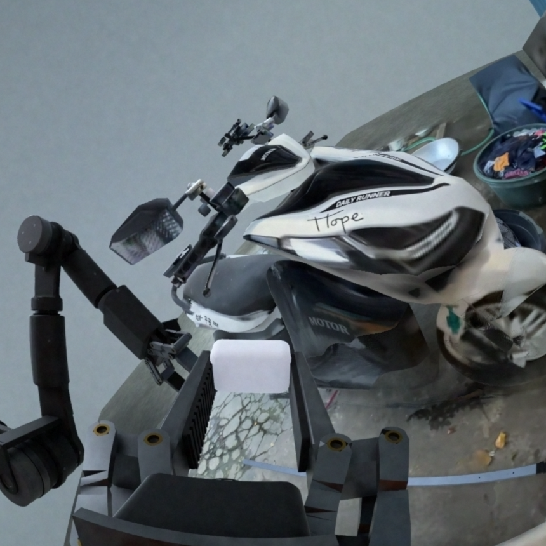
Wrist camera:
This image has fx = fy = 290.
How far away does the white scooter @ (344, 272) sit from the point where this was shot?
[a] 471 mm
[b] 217 mm
a
For this image, determine the depth of the long blue-grey strip @ (512, 472).
[a] 1936 mm
[b] 916 mm
[c] 434 mm
[d] 4089 mm
c
Estimate how far from the lens pixel (522, 345) is.
[a] 1748 mm
[b] 942 mm
[c] 274 mm
[d] 508 mm
d
